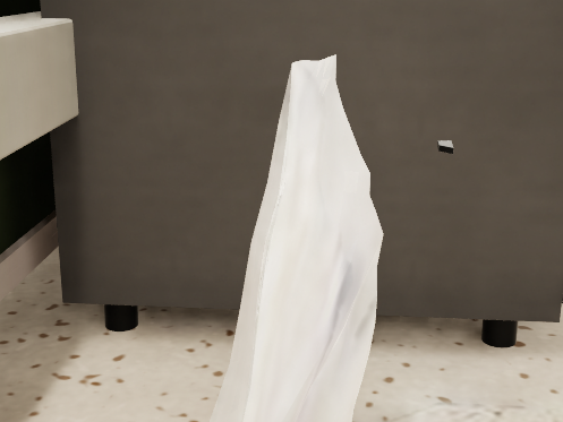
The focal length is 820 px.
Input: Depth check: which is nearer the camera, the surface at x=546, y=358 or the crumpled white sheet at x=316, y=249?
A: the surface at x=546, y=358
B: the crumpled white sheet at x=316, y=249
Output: B
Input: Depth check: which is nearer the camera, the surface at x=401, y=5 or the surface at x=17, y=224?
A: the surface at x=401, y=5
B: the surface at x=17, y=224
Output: A
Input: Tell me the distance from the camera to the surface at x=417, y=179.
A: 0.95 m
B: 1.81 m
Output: A
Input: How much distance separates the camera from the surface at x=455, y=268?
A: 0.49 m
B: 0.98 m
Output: B
